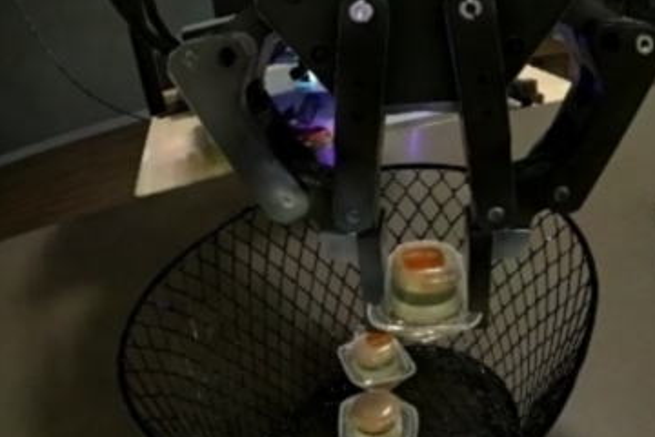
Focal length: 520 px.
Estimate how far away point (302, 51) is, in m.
0.127
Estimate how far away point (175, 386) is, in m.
0.300
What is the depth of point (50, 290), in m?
0.406
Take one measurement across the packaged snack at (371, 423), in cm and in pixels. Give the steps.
Real size ≈ 3.9 cm
Edges: (338, 423), (418, 423)
Size in the image = 418 - 338 = 80 px
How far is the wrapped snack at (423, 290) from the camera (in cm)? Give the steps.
Real size ≈ 3.3 cm
Edges: (365, 309), (465, 277)
Size in the image = √((465 - 365)² + (309 - 277)²) = 105 px
Distance = focal length · real size / size in the image = 520 · 3.3 / 105 = 16.3 cm
